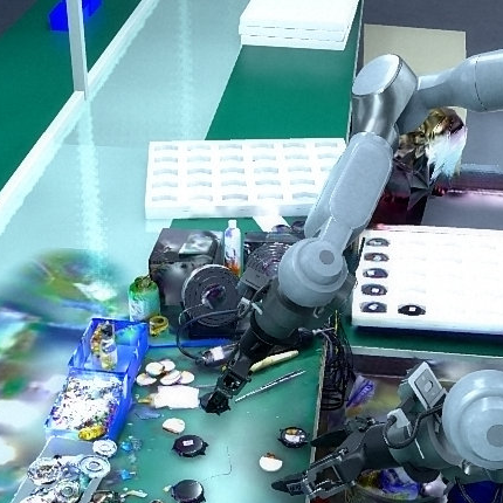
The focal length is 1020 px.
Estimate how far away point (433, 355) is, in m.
2.000
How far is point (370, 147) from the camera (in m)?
1.500
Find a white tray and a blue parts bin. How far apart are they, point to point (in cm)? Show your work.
White tray: at (440, 269), depth ≈ 216.4 cm
Blue parts bin: at (118, 420), depth ≈ 158.9 cm
Difference in the image plane ≈ 66.5 cm
Depth difference = 216.4 − 158.9 = 57.5 cm
Straight-line distance = √(difference in the image plane² + depth difference²) = √(66.5² + 57.5²) = 87.9 cm
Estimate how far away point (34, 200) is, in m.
2.287
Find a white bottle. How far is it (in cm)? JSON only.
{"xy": [232, 239], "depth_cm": 189.9}
